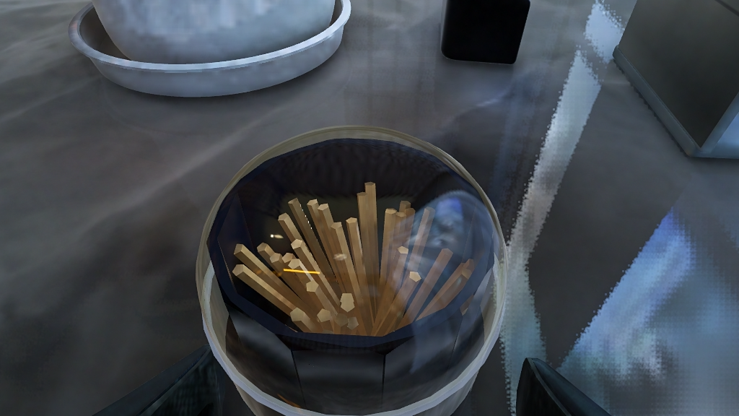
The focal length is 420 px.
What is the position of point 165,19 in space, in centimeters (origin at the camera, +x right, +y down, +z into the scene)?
(-9.4, -8.7, 19.7)

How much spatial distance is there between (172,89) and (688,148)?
0.238 meters

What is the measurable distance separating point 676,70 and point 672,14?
0.091 feet

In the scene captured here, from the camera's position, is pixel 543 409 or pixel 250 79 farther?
pixel 250 79

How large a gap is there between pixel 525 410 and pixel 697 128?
0.158m

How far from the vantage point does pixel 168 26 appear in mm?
199

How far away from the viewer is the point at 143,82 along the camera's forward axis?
210 mm

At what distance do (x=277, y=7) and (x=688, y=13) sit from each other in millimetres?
186

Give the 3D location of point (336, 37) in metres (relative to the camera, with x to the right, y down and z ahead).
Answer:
(-0.019, -0.098, 0.244)

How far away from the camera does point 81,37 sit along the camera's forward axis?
224 mm

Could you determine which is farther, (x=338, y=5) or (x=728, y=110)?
(x=338, y=5)

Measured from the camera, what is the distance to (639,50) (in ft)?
0.731

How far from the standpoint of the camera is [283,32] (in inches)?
8.52

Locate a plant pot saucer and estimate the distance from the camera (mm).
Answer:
(221, 76), 207 mm

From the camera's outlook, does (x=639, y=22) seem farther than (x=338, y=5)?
No

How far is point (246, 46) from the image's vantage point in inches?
8.30

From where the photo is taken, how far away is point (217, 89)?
21.2 centimetres

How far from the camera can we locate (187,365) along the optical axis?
8.4 cm
